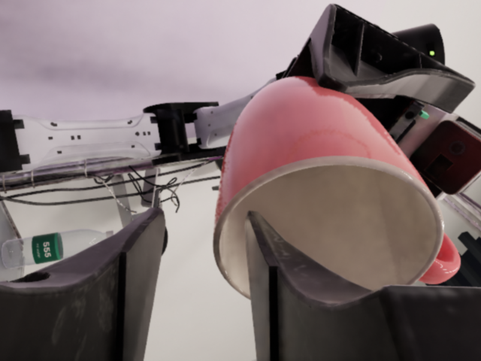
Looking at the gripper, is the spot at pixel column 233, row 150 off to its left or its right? Right
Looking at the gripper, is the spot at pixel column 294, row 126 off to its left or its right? Right
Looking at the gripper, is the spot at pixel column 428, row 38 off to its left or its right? Right
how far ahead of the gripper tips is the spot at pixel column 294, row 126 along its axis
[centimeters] Approximately 1.6cm
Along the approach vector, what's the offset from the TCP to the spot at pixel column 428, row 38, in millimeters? Approximately 195mm
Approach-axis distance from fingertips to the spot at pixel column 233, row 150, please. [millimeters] Approximately 24mm
